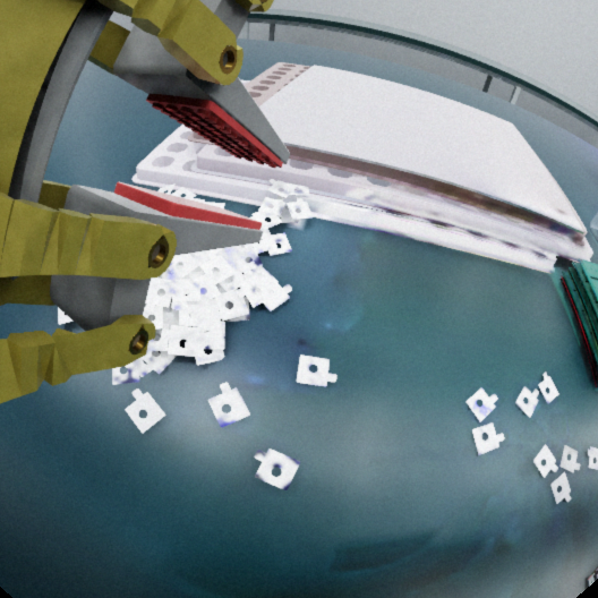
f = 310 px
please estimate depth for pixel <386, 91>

approximately 365 mm

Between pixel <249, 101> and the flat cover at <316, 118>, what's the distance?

approximately 245 mm

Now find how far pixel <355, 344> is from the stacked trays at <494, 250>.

approximately 170 mm

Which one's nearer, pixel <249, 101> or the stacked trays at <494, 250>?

pixel <249, 101>

